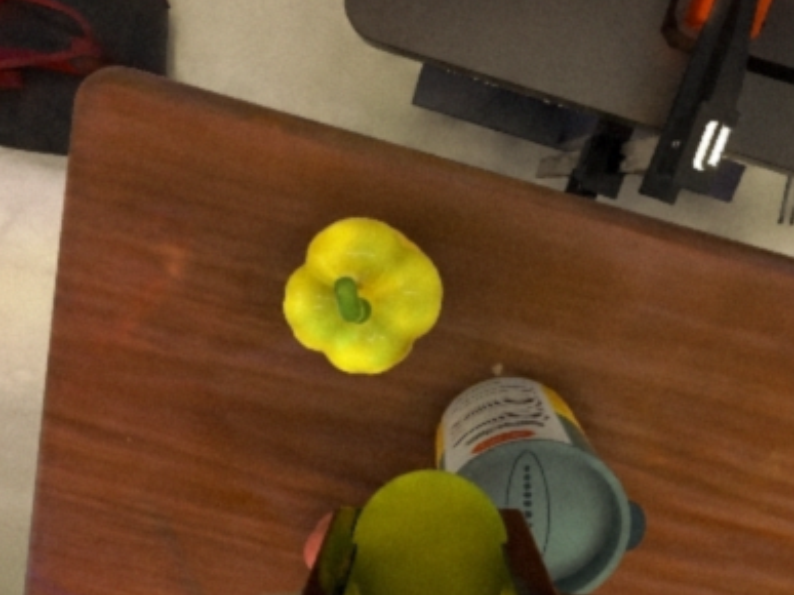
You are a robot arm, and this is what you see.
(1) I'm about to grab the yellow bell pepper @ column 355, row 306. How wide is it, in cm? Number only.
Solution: 4
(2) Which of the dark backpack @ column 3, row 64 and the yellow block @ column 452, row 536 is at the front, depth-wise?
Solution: yellow block
